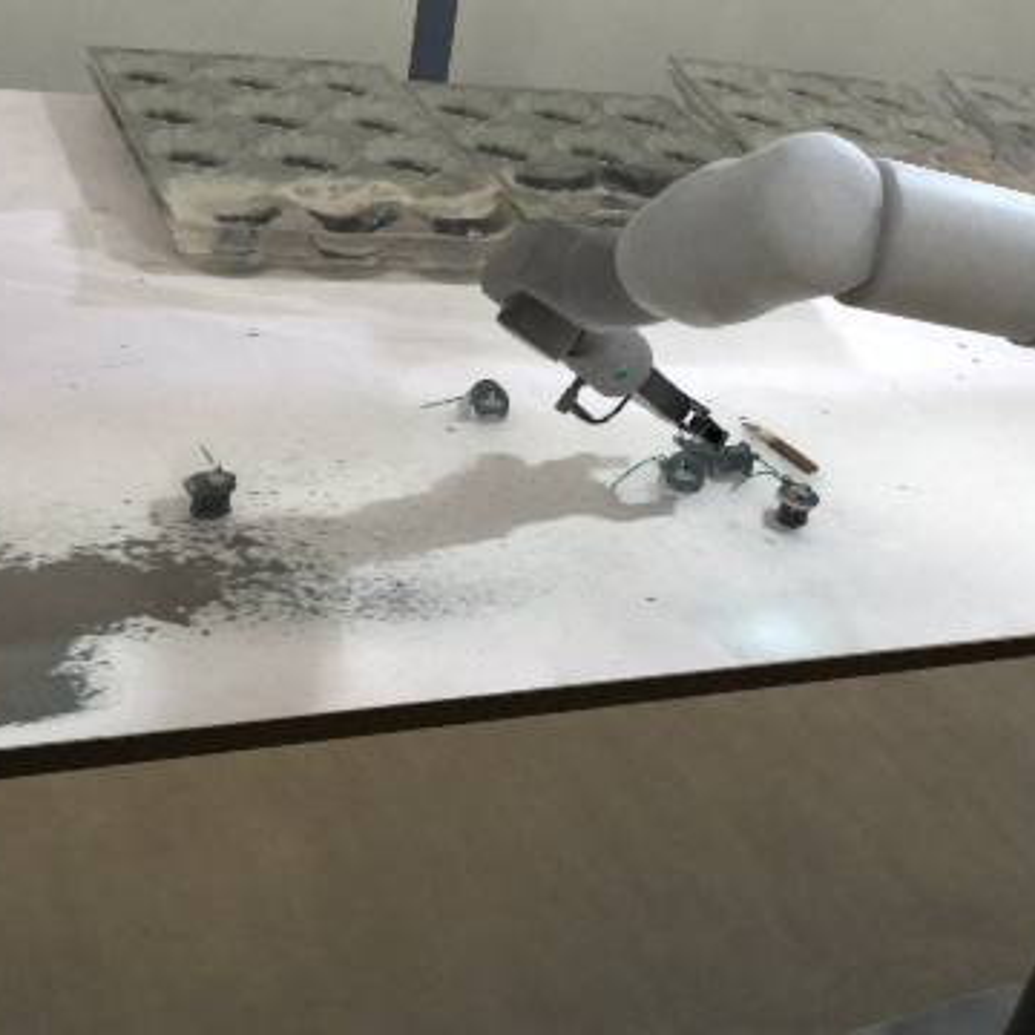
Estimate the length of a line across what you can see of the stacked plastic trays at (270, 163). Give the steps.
Real span ≈ 37.6 cm
Opposite edges: (126, 154), (485, 178)
Span in the image = √((485 − 126)² + (178 − 154)²) = 360 px
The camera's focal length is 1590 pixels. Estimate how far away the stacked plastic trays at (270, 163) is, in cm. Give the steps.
Depth = focal length × real span / span in the image = 1590 × 37.6 / 360 = 166.1 cm
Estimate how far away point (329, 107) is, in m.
1.853
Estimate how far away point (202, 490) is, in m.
1.198
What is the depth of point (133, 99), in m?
1.767
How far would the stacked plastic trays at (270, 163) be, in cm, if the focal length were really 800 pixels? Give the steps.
Depth = focal length × real span / span in the image = 800 × 37.6 / 360 = 83.6 cm
